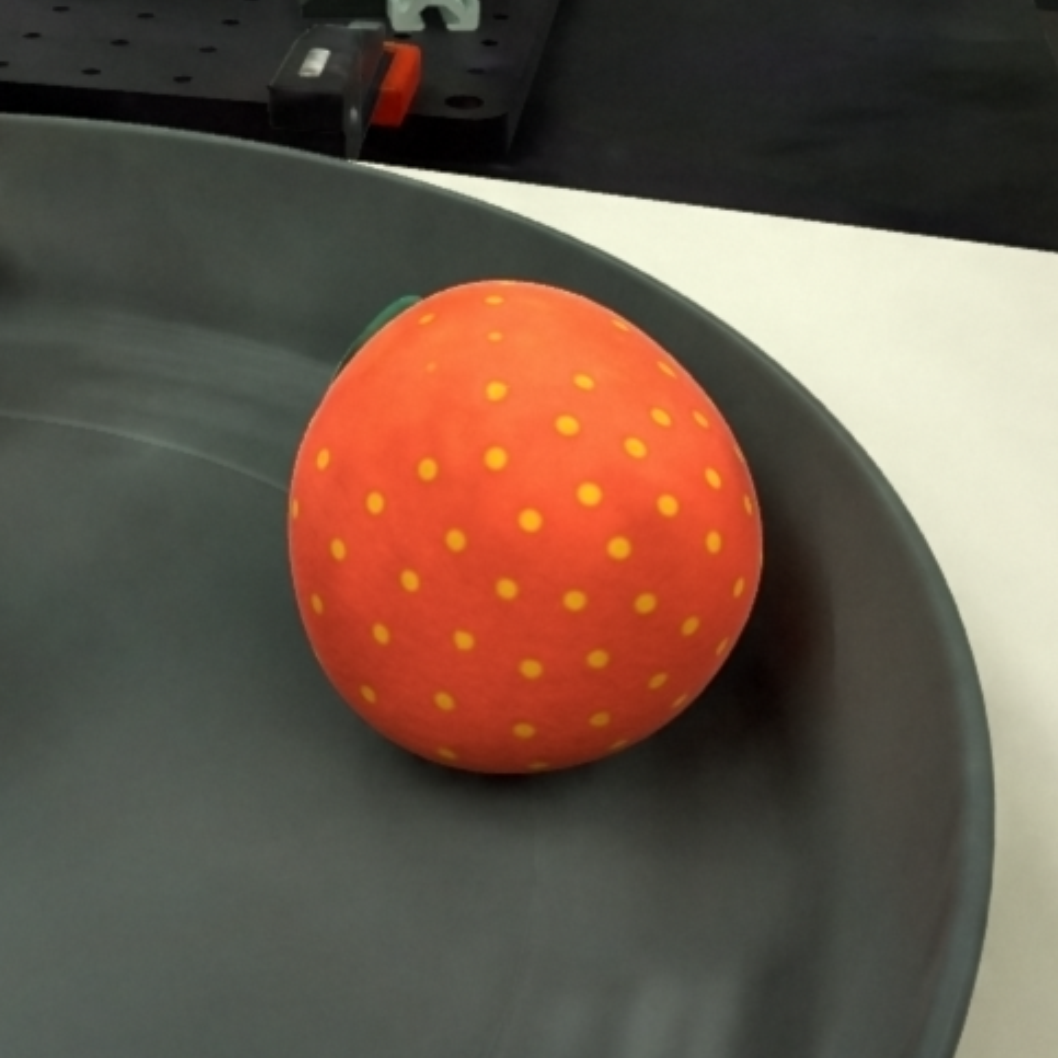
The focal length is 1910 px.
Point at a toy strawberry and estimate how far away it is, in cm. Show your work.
Position in the image: (463, 463)
Endpoints: (412, 753), (627, 322)
Size in pixels = √((627 − 412)² + (753 − 322)²) = 482 px
Actual size ≈ 4.9 cm
Distance from the camera = focal length × actual size / size in pixels = 1910 × 4.9 / 482 = 19.4 cm
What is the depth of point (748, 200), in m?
0.49
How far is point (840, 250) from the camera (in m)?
0.35
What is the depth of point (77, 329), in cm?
28.5
